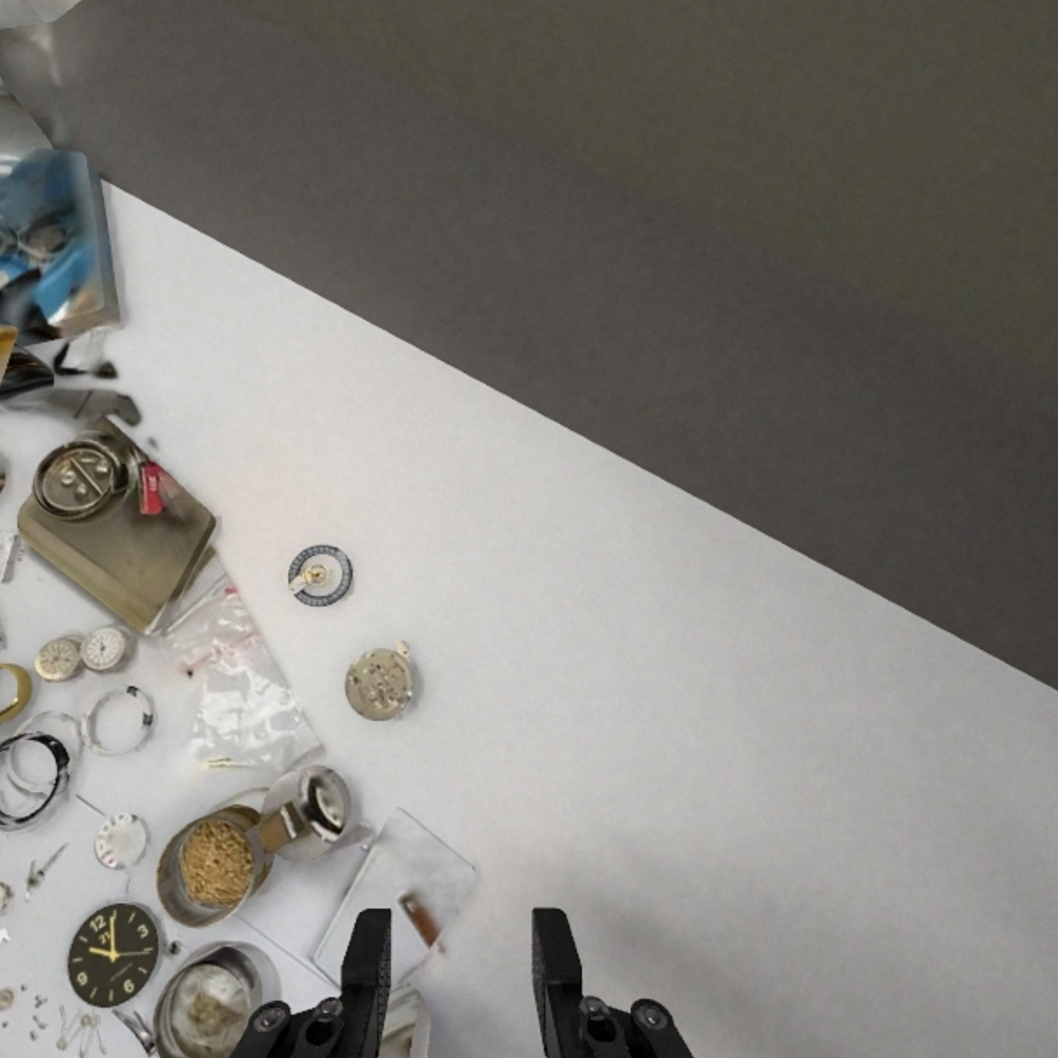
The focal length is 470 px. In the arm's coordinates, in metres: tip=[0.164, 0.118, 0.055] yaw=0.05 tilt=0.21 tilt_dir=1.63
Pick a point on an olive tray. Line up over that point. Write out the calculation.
Olive tray: at (84, 530)
Going straight down, the gripper lands at: (462, 866)
Gap right in the image: about -0.154 m
Gap up in the image: about 0.121 m
Image right, in the arm's axes = (cos(yaw), sin(yaw)) = (cos(0.05), sin(0.05)) = (0.999, 0.050)
Image up, in the arm's axes = (-sin(yaw), cos(yaw)) = (-0.050, 0.999)
Move = gap right * image right + gap up * image up = -0.154 * (0.999, 0.050) + 0.121 * (-0.050, 0.999) = (-0.160, 0.113) m
New position = tip + move = (0.164, 0.118) + (-0.160, 0.113) = (0.004, 0.231) m
Length of the move = sqrt((-0.160)^2 + 0.113^2) = 0.196 m
Lined up before moving (within 0.02 m)? 0.196 >= 0.02, so no
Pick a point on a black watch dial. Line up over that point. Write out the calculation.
Black watch dial: at (103, 980)
Going straight down, the gripper lands at: (462, 866)
Gap right in the image: about -0.119 m
Gap up in the image: about -0.034 m
Image right, in the arm's axes = (cos(yaw), sin(yaw)) = (cos(0.05), sin(0.05)) = (0.999, 0.050)
Image up, in the arm's axes = (-sin(yaw), cos(yaw)) = (-0.050, 0.999)
Move = gap right * image right + gap up * image up = -0.119 * (0.999, 0.050) + (-0.034) * (-0.050, 0.999) = (-0.117, -0.040) m
New position = tip + move = (0.164, 0.118) + (-0.117, -0.040) = (0.047, 0.078) m
Length of the move = sqrt((-0.117)^2 + (-0.040)^2) = 0.124 m
Lined up before moving (within 0.02 m)? 0.124 >= 0.02, so no
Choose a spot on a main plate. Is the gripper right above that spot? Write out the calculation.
Main plate: at (390, 676)
Going straight down, the gripper lands at: (462, 866)
Gap right in the image: about -0.028 m
Gap up in the image: about 0.063 m
Image right, in the arm's axes = (cos(yaw), sin(yaw)) = (cos(0.05), sin(0.05)) = (0.999, 0.050)
Image up, in the arm's axes = (-sin(yaw), cos(yaw)) = (-0.050, 0.999)
Move = gap right * image right + gap up * image up = -0.028 * (0.999, 0.050) + 0.063 * (-0.050, 0.999) = (-0.031, 0.062) m
New position = tip + move = (0.164, 0.118) + (-0.031, 0.062) = (0.133, 0.180) m
Length of the move = sqrt((-0.031)^2 + 0.062^2) = 0.069 m
Lined up (within 0.02 m)? 0.069 >= 0.02, so no
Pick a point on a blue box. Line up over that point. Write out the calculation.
Blue box: at (13, 251)
Going straight down, the gripper lands at: (462, 866)
Gap right in the image: about -0.210 m
Gap up in the image: about 0.256 m
Image right, in the arm's axes = (cos(yaw), sin(yaw)) = (cos(0.05), sin(0.05)) = (0.999, 0.050)
Image up, in the arm's axes = (-sin(yaw), cos(yaw)) = (-0.050, 0.999)
Move = gap right * image right + gap up * image up = -0.210 * (0.999, 0.050) + 0.256 * (-0.050, 0.999) = (-0.223, 0.245) m
New position = tip + move = (0.164, 0.118) + (-0.223, 0.245) = (-0.059, 0.363) m
Length of the move = sqrt((-0.223)^2 + 0.245^2) = 0.331 m
Lined up before moving (within 0.02 m)? 0.331 >= 0.02, so no
